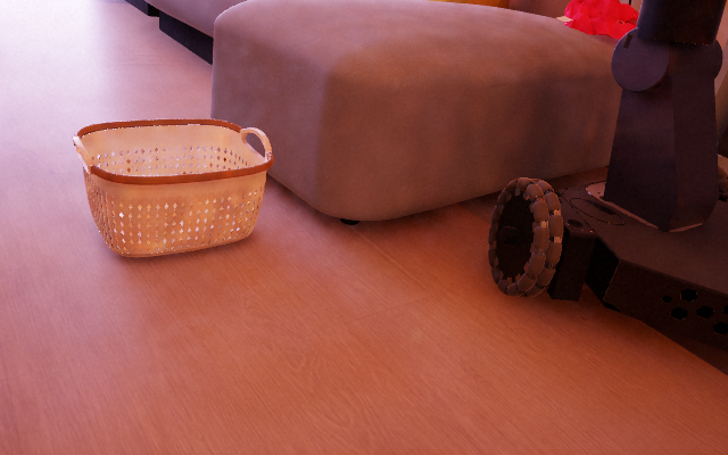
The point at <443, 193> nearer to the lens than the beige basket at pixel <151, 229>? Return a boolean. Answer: false
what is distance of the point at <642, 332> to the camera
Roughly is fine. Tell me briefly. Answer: The depth is 98 centimeters.
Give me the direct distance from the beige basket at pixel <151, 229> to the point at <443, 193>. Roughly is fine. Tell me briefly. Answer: Roughly 54 centimeters.
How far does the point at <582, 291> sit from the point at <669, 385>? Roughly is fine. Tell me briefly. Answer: 24 centimeters or so.
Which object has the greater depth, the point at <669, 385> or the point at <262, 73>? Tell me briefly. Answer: The point at <262, 73>.
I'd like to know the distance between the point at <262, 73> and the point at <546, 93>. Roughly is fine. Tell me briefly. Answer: That's roughly 59 centimeters.
